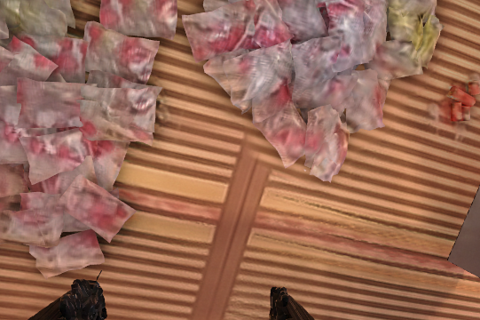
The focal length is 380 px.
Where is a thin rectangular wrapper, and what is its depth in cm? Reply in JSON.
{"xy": [57, 153], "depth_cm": 22.1}
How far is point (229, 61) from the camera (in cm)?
23.4
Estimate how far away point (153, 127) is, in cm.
23.4
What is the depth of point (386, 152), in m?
0.275
